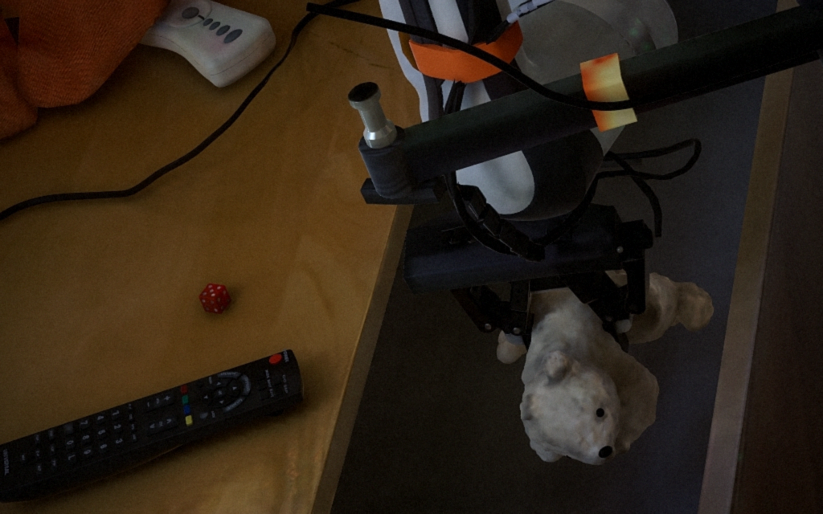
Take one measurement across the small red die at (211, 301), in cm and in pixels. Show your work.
Physical size ≈ 2.3 cm
Edge pixels: (204, 311), (224, 285)
Size in the image = sqrt((224 - 204)^2 + (311 - 285)^2) = 33 px
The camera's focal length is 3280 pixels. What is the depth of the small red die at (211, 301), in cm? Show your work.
Depth = focal length * physical size / size in the image = 3280 * 2.3 / 33 = 228.6 cm
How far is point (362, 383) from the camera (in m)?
2.15
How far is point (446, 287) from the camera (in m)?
2.05
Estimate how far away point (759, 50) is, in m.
1.58
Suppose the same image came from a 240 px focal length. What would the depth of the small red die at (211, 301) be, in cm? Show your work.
Depth = focal length * physical size / size in the image = 240 * 2.3 / 33 = 16.7 cm
